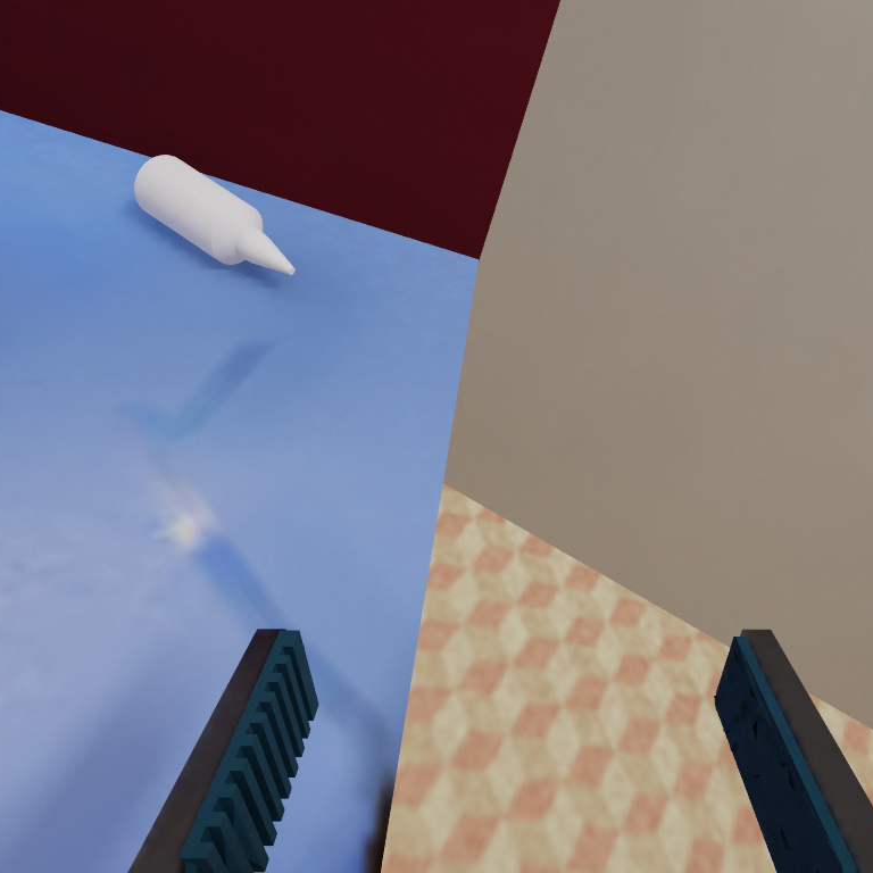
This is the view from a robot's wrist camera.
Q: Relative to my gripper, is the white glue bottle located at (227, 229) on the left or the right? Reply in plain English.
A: From what I can see, left.
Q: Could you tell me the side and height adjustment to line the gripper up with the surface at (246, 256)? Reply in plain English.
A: Jog 0.136 metres left and 0.045 metres up.
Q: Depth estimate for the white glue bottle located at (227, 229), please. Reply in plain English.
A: Estimated at 0.276 metres.
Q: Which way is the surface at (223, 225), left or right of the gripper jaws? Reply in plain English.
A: Going by the photo, left.
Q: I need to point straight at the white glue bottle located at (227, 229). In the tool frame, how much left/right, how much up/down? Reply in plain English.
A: Go 0.142 metres left and 0.058 metres up.
